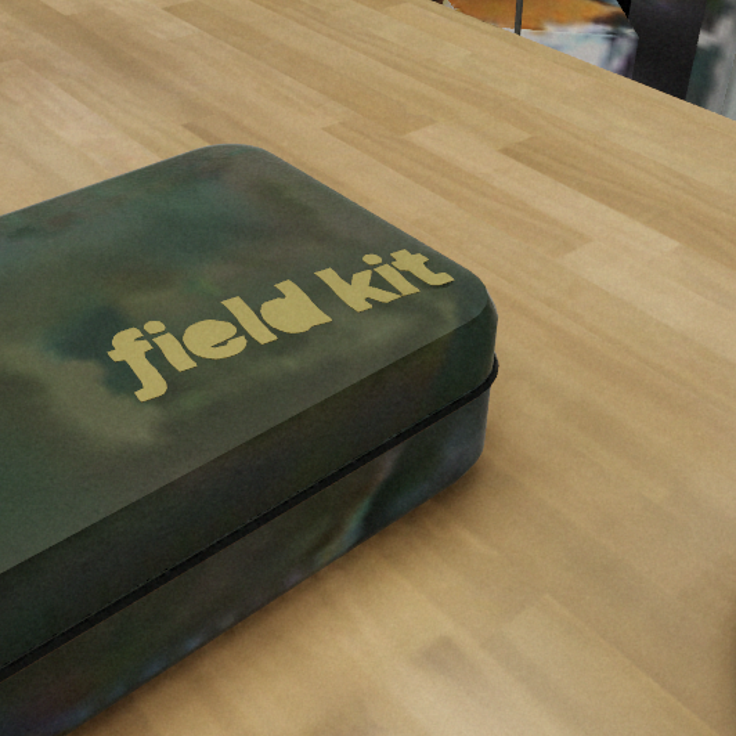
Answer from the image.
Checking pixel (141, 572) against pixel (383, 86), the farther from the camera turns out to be pixel (383, 86).
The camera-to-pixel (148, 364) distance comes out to 25.5 cm.
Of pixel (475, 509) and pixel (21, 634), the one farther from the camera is pixel (475, 509).
